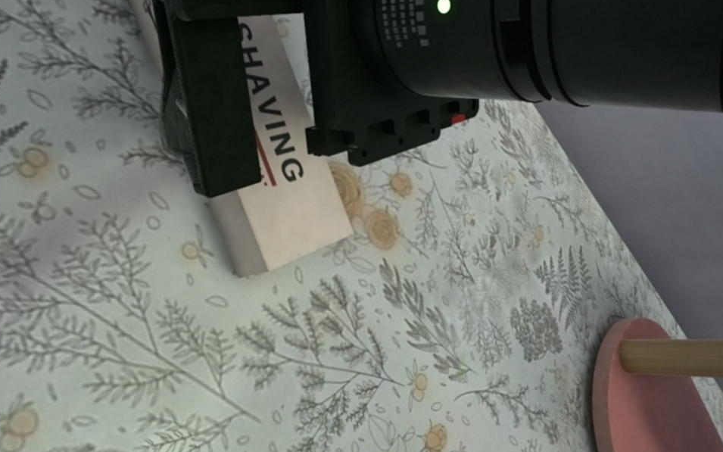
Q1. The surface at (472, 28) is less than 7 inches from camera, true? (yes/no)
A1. Yes

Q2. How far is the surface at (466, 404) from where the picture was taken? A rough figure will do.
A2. 14 inches

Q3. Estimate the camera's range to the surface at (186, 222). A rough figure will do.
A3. 10 inches

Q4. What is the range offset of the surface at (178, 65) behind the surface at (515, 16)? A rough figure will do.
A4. 1 inch

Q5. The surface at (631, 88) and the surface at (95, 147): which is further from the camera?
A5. The surface at (95, 147)

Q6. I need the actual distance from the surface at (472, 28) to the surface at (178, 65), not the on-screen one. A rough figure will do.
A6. 3 inches

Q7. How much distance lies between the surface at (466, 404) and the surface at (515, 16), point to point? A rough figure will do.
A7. 12 inches

